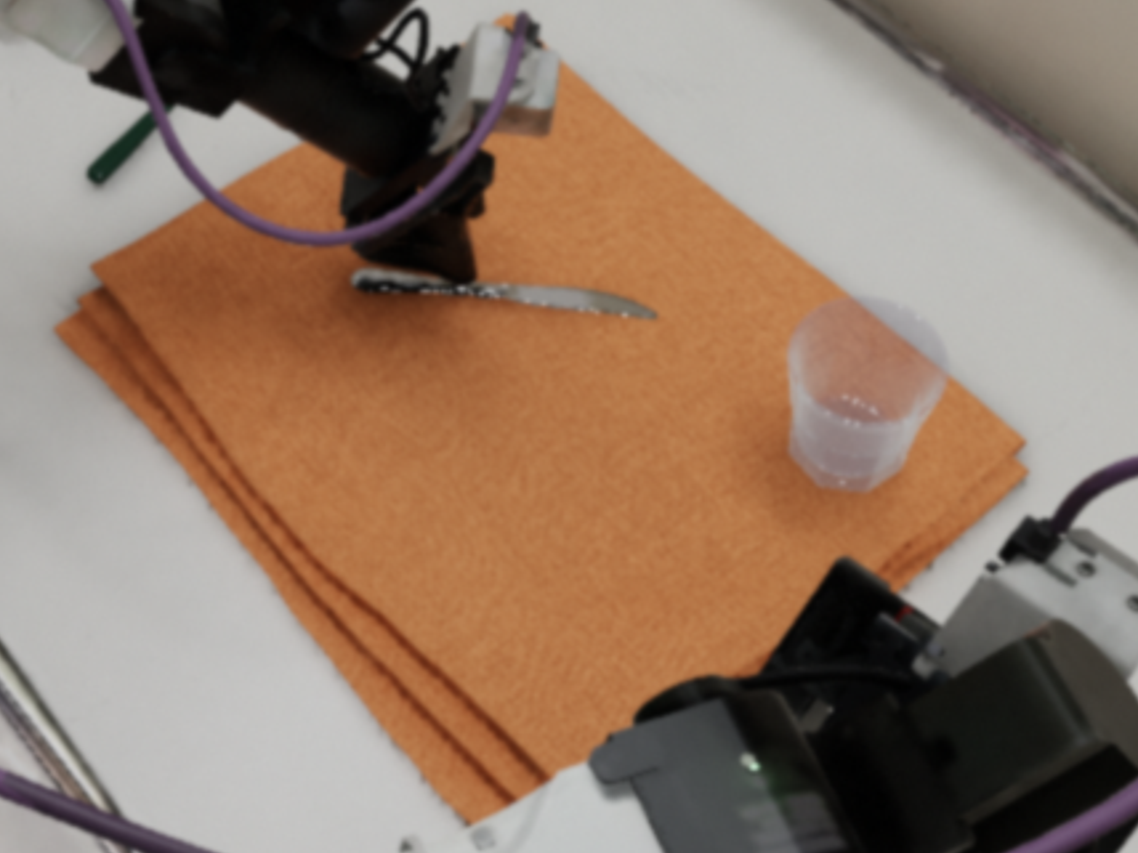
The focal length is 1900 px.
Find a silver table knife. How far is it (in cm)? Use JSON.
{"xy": [570, 296], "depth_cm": 116.6}
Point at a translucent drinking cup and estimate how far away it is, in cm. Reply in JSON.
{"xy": [836, 352], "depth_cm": 107.5}
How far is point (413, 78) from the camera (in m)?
0.98
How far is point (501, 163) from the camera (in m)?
1.23
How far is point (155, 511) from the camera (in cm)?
110.5
